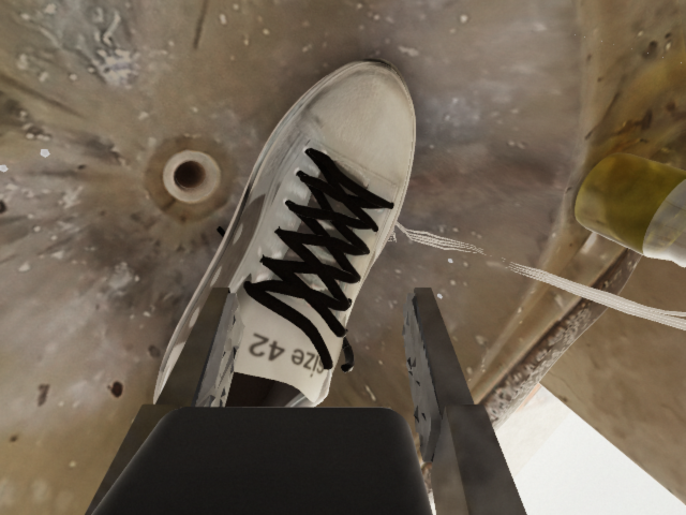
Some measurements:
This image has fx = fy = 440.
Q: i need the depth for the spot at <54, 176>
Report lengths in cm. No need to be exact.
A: 28 centimeters.
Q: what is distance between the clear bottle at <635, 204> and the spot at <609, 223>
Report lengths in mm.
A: 21 millimeters.
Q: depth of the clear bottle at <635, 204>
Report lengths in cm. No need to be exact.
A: 28 centimeters.
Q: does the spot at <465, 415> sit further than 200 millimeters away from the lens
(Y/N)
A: N.
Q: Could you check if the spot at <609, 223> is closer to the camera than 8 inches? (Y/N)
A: N.
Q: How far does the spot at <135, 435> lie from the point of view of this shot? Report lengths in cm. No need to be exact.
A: 8 centimeters.
